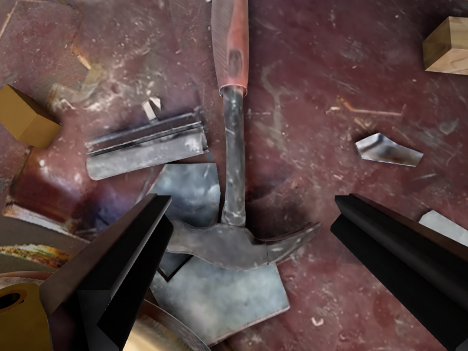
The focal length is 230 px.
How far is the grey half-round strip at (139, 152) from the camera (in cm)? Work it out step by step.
Real span: about 11.1 cm
Endpoints: (85, 166), (205, 136)
Span in the image = sqrt((205 - 85)^2 + (166 - 136)^2) = 124 px
Distance = focal length * real span / span in the image = 230 * 11.1 / 124 = 20.6 cm
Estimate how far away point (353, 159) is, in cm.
20.5
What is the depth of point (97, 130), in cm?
23.4
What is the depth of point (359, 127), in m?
0.209
